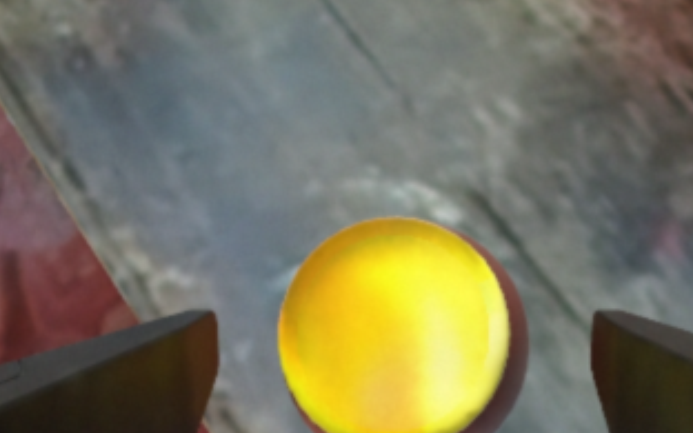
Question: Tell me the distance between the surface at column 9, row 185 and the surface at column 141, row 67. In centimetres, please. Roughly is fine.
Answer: Looks like 96 cm.

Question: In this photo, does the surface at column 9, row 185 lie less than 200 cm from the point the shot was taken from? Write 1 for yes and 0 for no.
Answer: 1

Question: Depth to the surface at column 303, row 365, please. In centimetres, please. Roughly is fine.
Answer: The camera is 10 cm from the surface at column 303, row 365.

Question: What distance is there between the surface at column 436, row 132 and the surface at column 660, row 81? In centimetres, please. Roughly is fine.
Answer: roughly 9 cm

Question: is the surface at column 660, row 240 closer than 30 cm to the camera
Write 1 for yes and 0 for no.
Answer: 1

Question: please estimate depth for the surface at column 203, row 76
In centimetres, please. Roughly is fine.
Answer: Close to 27 cm.

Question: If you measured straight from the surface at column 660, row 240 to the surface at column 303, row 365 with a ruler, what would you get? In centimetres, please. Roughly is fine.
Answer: Straight line: 18 cm.

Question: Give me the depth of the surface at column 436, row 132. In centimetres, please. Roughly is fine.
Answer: About 26 cm from the camera.

